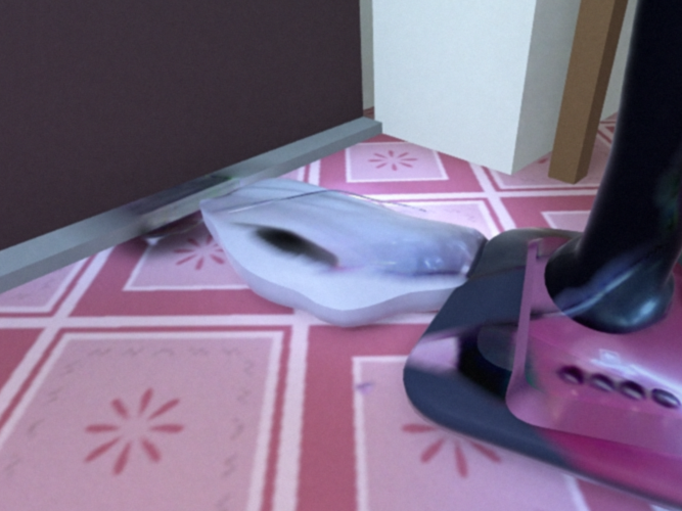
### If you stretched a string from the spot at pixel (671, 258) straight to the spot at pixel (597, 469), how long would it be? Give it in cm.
17.2 cm

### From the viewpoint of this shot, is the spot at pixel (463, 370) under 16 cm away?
no

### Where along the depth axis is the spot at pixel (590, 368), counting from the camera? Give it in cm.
34.9 cm

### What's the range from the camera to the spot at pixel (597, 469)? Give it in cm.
31.2 cm

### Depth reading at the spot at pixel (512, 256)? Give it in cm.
48.4 cm

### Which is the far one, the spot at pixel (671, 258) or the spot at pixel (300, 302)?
the spot at pixel (300, 302)

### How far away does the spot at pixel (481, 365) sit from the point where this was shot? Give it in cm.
37.2 cm

